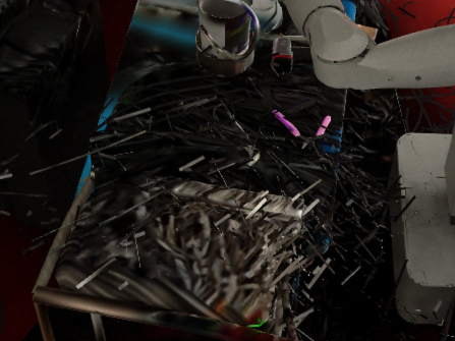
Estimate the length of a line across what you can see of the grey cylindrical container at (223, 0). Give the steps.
Actual size ~ 14.8 cm
Edge pixels: (199, 20), (258, 20)
Size in pixels = 258 - 199 = 59 px
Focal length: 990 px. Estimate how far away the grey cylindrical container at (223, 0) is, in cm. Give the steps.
Distance from the camera = focal length * actual size / size in pixels = 990 * 14.8 / 59 = 248.3 cm
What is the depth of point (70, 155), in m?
2.736
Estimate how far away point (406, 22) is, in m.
3.412
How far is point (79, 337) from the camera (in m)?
2.608
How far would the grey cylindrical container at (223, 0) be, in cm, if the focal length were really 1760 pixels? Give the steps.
Distance from the camera = focal length * actual size / size in pixels = 1760 * 14.8 / 59 = 441.5 cm
